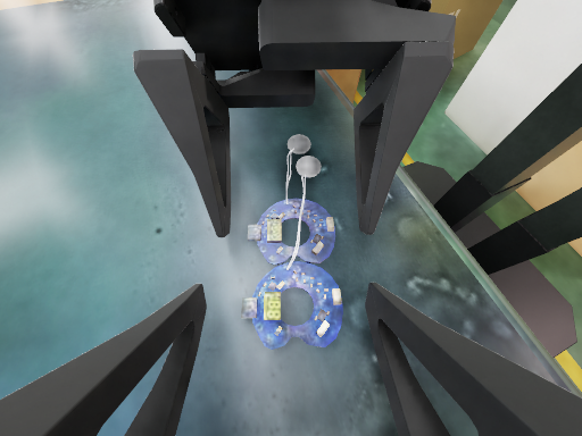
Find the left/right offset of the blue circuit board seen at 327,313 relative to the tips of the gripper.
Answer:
Right by 22 mm
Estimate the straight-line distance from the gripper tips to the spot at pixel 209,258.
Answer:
60 mm
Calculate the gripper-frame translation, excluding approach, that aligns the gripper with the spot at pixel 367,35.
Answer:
Right by 30 mm / up by 97 mm
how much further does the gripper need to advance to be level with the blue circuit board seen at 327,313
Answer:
11 mm
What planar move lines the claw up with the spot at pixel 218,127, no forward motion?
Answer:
Left by 37 mm / up by 62 mm
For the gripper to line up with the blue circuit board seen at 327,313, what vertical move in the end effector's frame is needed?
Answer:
Down by 25 mm
